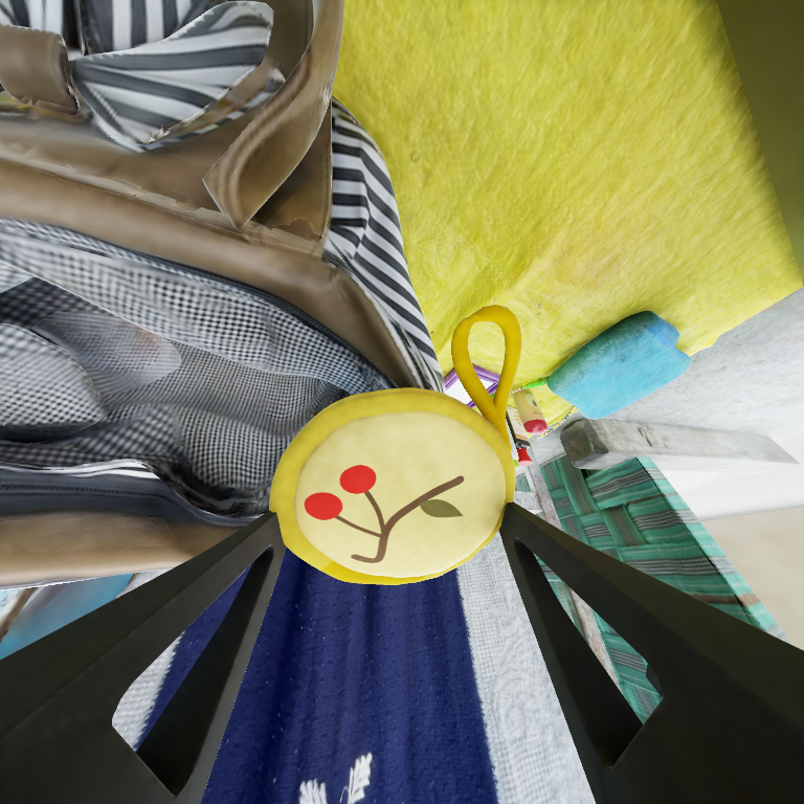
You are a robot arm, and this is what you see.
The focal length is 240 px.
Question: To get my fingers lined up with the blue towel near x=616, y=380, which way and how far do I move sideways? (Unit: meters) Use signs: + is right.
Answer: 0.309

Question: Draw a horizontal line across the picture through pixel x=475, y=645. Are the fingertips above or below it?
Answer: Above.

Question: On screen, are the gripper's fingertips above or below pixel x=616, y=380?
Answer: Below.

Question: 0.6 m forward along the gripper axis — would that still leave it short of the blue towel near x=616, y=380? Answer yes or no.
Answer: No.

